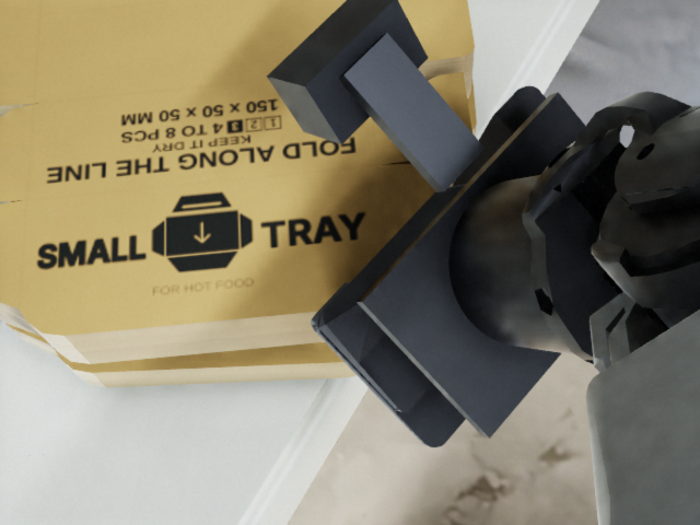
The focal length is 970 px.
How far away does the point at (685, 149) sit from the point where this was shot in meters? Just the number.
0.208
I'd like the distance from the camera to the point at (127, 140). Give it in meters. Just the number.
0.437
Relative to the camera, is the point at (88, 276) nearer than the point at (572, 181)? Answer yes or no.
no
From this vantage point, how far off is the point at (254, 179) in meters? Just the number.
0.425
